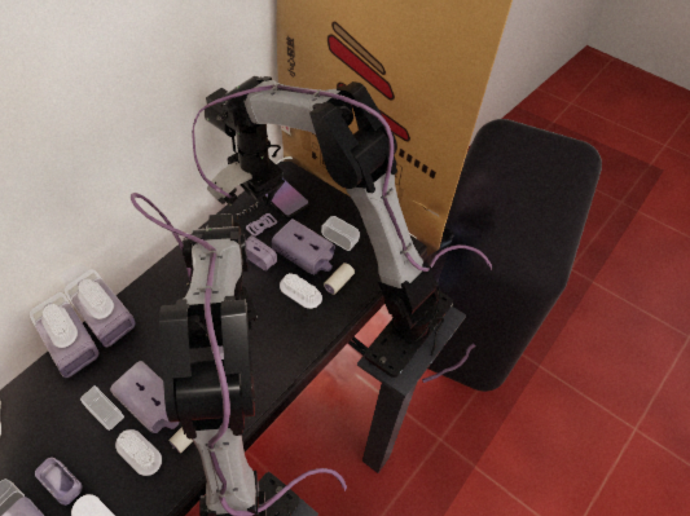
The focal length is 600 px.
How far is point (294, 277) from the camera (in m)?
1.177
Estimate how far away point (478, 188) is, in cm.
144.7
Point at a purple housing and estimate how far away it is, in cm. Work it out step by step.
Position in the image: (145, 405)
Edges: (124, 373), (177, 426)
Apparent span = √((177 − 124)² + (426 − 373)²) = 75 px
Physical span ≈ 13.1 cm
Depth = focal length × physical span / apparent span = 600 × 13.1 / 75 = 104.8 cm
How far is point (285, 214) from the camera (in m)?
1.294
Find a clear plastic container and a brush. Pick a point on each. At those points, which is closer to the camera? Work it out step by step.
Clear plastic container: at (341, 238), depth ≈ 125.9 cm
Brush: at (143, 454), depth ≈ 98.2 cm
Compare the depths: 98.2 < 125.9
Closer to the camera: brush
